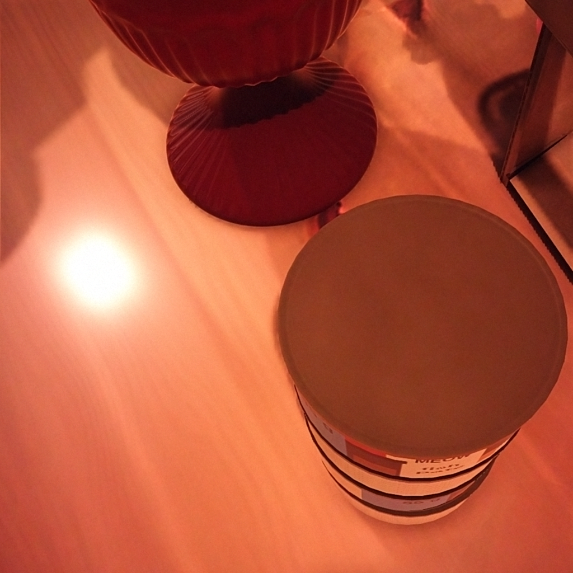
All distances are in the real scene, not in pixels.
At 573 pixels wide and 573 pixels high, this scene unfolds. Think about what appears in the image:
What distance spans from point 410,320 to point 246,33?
11.6 cm

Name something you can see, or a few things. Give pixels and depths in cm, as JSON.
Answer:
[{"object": "can", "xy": [435, 318], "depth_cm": 16.1}]

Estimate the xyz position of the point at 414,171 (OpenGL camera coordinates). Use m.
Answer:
(0.063, 0.057, -0.335)

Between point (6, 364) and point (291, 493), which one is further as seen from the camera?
point (6, 364)

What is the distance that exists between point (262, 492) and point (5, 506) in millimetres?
110

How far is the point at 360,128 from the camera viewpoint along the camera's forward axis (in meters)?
0.334

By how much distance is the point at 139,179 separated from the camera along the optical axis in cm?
35.4

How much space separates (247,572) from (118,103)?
256 millimetres

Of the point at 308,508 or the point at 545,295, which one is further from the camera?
the point at 308,508

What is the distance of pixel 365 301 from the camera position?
0.539ft

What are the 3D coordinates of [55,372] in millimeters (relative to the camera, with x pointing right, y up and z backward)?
(-106, -40, -310)

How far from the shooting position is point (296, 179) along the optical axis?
321mm

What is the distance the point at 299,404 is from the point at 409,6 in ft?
0.786

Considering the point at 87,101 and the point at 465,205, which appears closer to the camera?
the point at 465,205

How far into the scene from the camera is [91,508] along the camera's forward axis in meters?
0.280

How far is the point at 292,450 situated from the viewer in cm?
28.1

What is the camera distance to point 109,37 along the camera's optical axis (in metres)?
0.403

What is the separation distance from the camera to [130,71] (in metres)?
0.389
